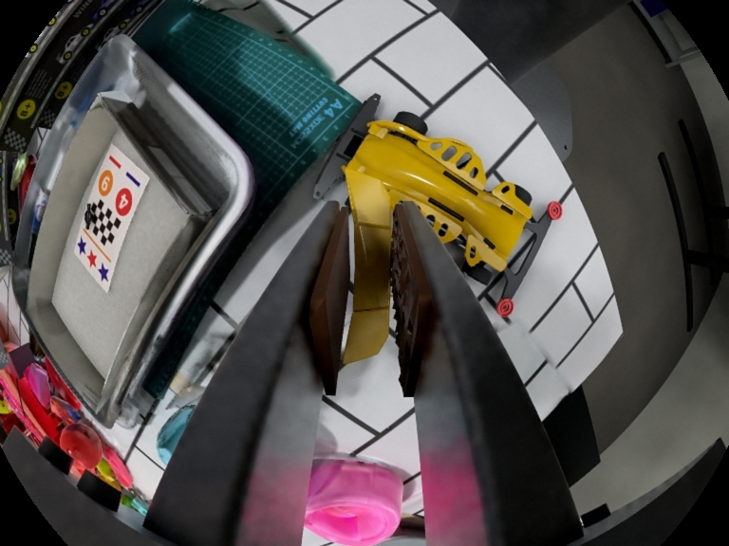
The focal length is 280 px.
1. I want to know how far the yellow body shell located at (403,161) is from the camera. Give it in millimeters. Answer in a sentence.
The yellow body shell located at (403,161) appears at a camera distance of 139 millimeters.
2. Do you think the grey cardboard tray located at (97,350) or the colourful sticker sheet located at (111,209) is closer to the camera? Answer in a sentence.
Between the grey cardboard tray located at (97,350) and the colourful sticker sheet located at (111,209), the one that comes first in depth is the colourful sticker sheet.
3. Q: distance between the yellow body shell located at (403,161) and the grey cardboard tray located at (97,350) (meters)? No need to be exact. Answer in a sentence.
Going straight from the yellow body shell located at (403,161) to the grey cardboard tray located at (97,350) covers 0.32 meters.
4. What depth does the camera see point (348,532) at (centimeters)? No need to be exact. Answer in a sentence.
From where the picture was taken, point (348,532) is about 19 centimeters away.
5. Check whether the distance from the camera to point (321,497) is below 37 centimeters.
Yep.
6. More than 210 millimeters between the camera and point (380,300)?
Nope.
